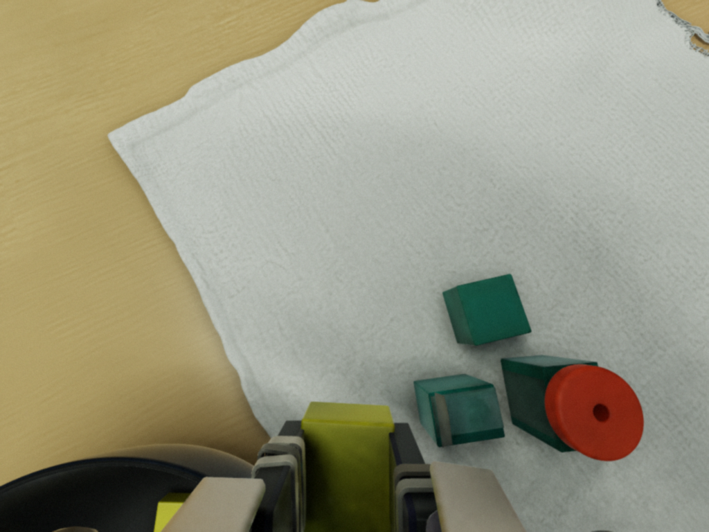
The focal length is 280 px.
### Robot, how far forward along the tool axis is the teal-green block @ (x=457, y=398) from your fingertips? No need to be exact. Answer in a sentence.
The teal-green block @ (x=457, y=398) is 4 cm ahead.

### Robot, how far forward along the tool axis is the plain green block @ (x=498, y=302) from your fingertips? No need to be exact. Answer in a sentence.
The plain green block @ (x=498, y=302) is 6 cm ahead.

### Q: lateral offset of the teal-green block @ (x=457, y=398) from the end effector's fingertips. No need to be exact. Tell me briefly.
Looks like 5 cm to the right.

